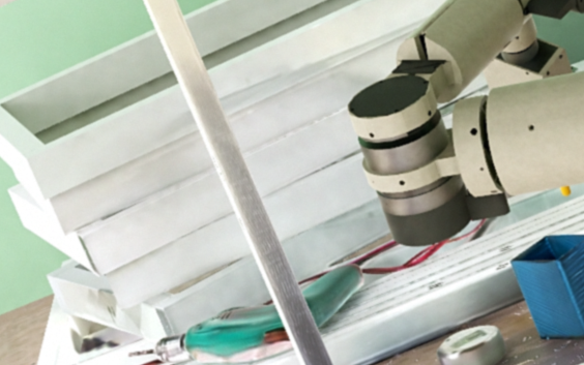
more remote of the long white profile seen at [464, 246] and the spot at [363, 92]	The long white profile seen at [464, 246]
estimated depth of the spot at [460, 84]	2.76 metres
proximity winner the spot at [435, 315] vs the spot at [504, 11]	The spot at [504, 11]
